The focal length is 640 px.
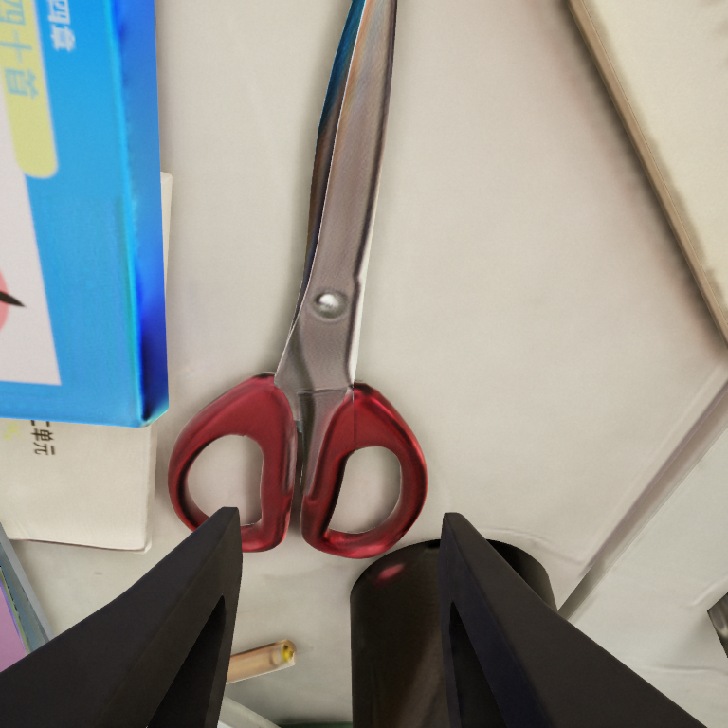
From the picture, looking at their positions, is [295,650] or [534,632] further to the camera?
[295,650]

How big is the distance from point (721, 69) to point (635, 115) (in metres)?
0.015

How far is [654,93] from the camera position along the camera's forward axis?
0.119 m

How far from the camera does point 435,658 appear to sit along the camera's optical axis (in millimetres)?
201

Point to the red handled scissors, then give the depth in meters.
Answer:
(314, 375), 0.167 meters

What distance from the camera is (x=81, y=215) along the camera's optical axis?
0.394ft

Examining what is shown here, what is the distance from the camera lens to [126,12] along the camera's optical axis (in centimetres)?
10.3

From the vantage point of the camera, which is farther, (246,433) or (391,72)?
(246,433)

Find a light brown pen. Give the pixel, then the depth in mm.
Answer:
(256,662), 283 mm

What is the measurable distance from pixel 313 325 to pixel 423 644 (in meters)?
0.115

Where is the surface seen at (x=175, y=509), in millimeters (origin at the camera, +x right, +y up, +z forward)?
(-60, -46, 202)

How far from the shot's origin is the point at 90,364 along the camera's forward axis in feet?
0.460

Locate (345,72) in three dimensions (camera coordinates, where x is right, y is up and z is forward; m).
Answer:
(-0.003, 0.054, 0.117)

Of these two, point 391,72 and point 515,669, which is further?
point 391,72

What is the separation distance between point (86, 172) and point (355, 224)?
0.053 metres

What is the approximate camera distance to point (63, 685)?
0.059m

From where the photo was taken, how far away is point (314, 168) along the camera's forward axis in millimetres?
130

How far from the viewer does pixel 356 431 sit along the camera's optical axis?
0.591 ft

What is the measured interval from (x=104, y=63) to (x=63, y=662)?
9.0cm
